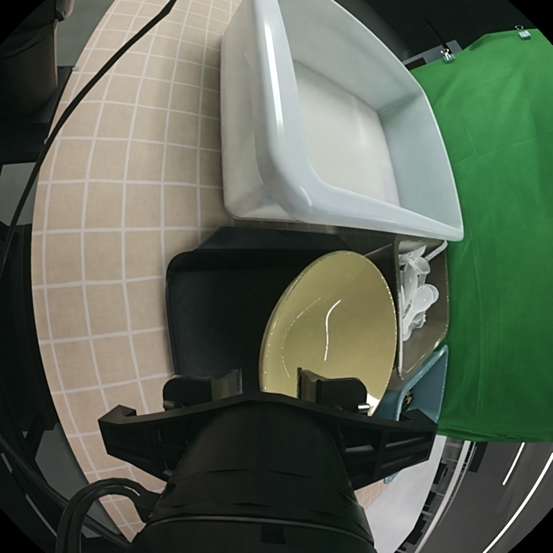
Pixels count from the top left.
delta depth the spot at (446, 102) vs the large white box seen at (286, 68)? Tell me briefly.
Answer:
Around 281 mm, I think.
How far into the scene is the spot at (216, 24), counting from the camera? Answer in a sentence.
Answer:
I'd say 247 mm.
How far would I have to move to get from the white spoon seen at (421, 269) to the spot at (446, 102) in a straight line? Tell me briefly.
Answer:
Best guess: 438 mm.
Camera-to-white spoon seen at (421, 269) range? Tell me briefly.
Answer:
About 458 mm from the camera.
